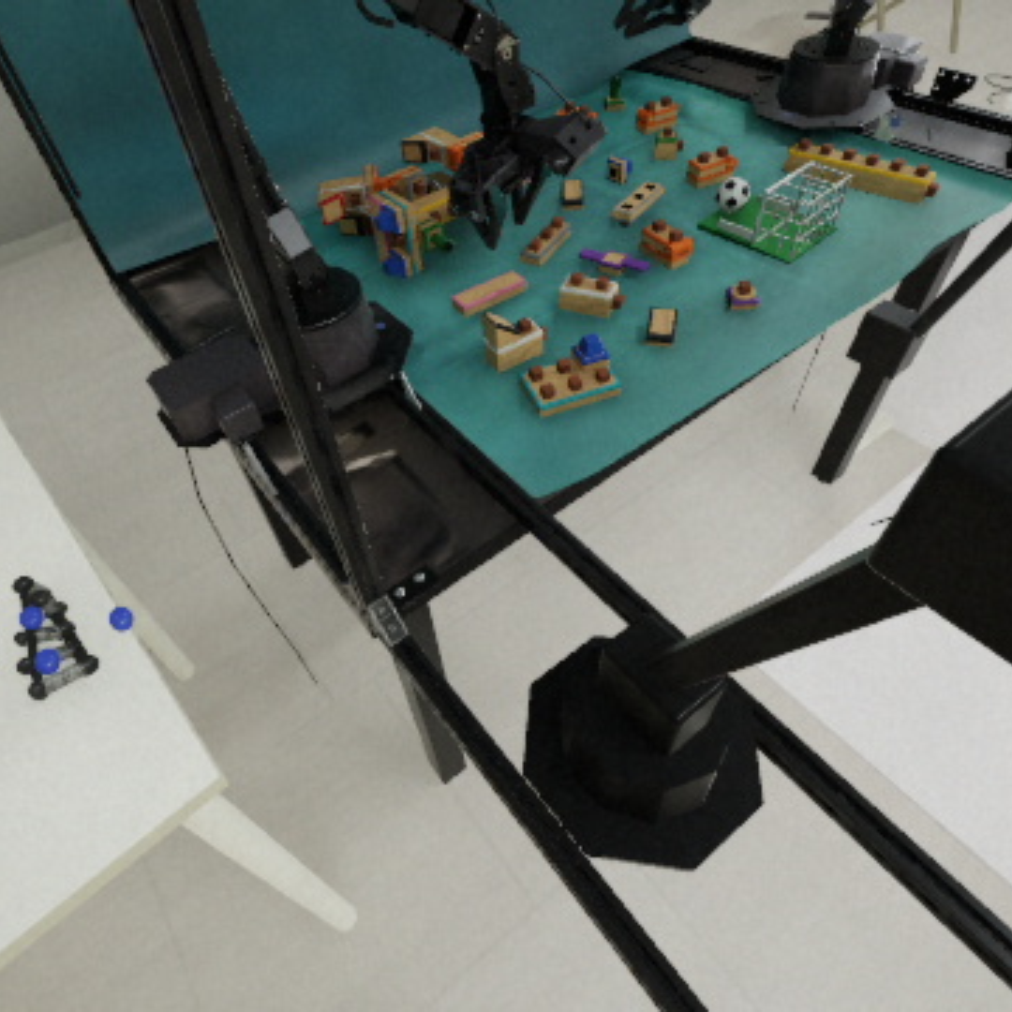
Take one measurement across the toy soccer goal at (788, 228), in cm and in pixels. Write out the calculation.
Real size ≈ 10.0 cm
Endpoints: (767, 188), (802, 255)
Apparent size = √((802 − 767)² + (255 − 188)²) = 76 px
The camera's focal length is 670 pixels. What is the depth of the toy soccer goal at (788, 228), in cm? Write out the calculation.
Distance from the camera = focal length × real size / apparent size = 670 × 10.0 / 76 = 88.2 cm
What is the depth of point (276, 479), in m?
0.69
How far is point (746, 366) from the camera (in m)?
0.74
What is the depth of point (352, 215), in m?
0.99
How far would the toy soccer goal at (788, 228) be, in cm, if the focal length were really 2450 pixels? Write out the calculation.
Distance from the camera = focal length × real size / apparent size = 2450 × 10.0 / 76 = 322.4 cm
